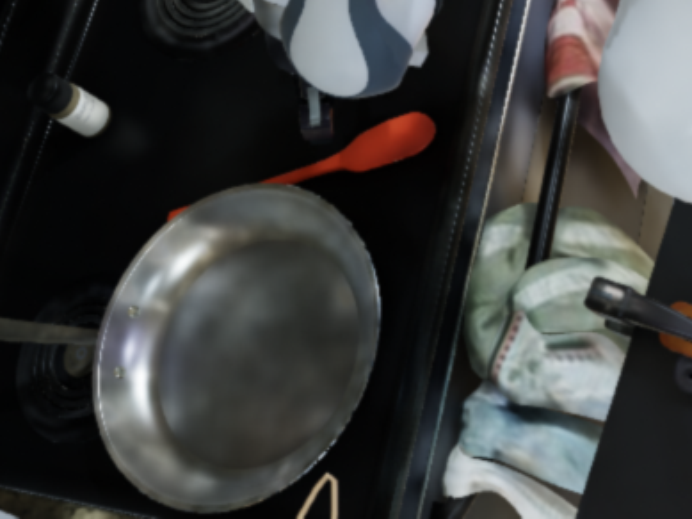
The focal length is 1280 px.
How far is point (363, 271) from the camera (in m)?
1.22
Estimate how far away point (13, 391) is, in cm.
134.8
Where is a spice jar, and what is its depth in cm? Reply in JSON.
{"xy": [70, 109], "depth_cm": 140.2}
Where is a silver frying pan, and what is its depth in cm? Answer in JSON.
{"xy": [228, 288], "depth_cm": 128.3}
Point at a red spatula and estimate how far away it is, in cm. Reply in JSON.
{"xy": [386, 139], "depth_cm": 129.5}
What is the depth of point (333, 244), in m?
1.25
